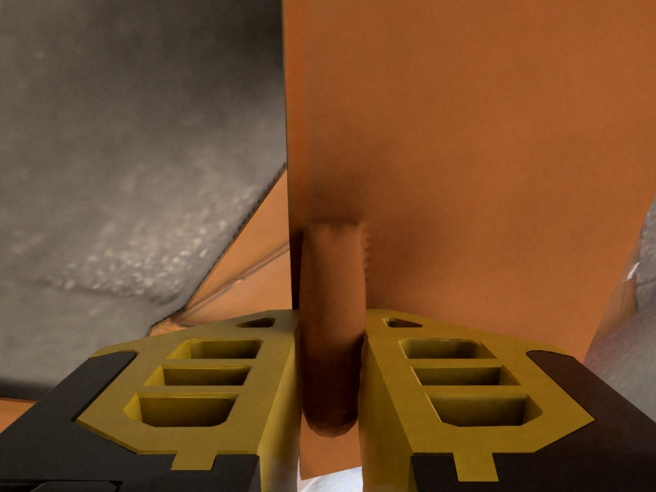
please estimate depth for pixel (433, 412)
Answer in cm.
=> 8
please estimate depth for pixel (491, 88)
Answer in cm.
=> 10
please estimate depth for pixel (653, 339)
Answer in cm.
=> 61
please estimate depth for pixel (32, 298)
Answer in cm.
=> 29
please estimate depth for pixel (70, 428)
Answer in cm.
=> 8
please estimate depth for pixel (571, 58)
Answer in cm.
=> 10
